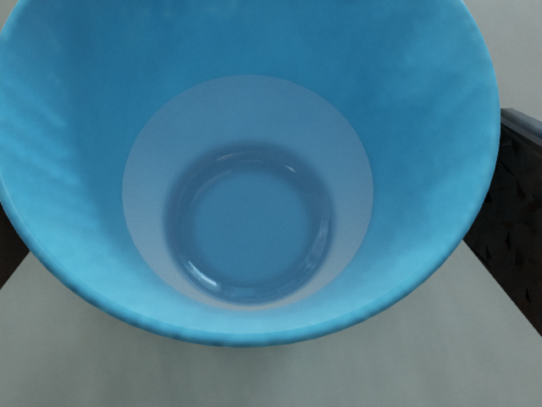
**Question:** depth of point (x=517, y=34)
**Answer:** around 17.4 cm

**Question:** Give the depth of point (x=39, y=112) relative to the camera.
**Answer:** around 7.5 cm

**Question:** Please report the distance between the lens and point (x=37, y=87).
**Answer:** around 7.5 cm

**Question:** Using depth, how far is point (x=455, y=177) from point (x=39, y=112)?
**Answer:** around 6.8 cm

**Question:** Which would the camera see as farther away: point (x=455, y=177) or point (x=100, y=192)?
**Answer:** point (x=100, y=192)

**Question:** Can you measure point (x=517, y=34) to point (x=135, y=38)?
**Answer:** around 14.9 cm

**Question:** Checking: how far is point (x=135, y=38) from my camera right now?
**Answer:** around 9.3 cm

